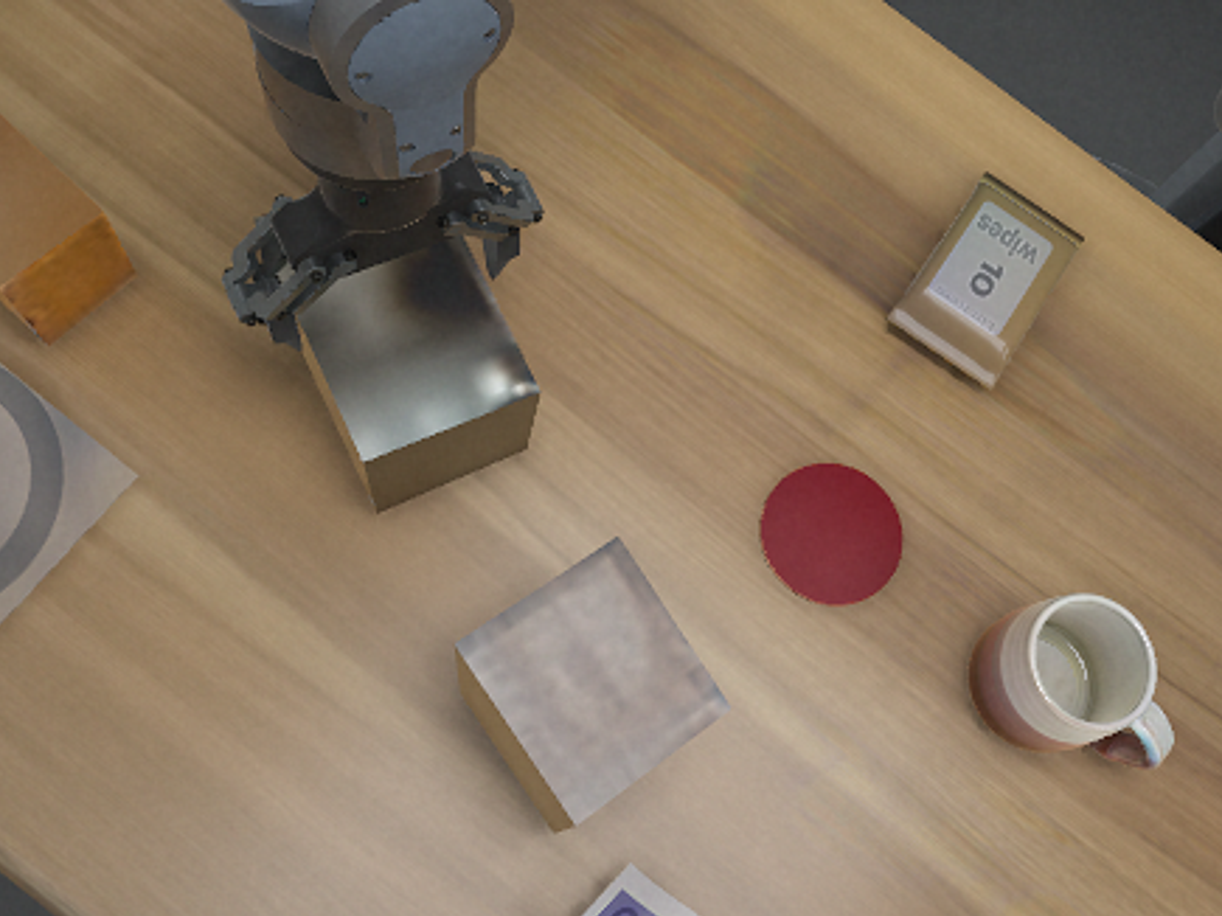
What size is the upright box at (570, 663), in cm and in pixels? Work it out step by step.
True size ≈ 9.4 cm
Edge pixels: (526, 596), (645, 774)
Size in the image = √((645 - 526)² + (774 - 596)²) = 214 px
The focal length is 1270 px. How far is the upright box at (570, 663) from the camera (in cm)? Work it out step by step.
Depth = focal length · true size / size in the image = 1270 · 9.4 / 214 = 55.8 cm
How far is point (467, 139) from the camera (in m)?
0.421
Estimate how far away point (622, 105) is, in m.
0.808
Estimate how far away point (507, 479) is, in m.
0.728
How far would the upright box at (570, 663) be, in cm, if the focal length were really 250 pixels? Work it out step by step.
Depth = focal length · true size / size in the image = 250 · 9.4 / 214 = 11.0 cm
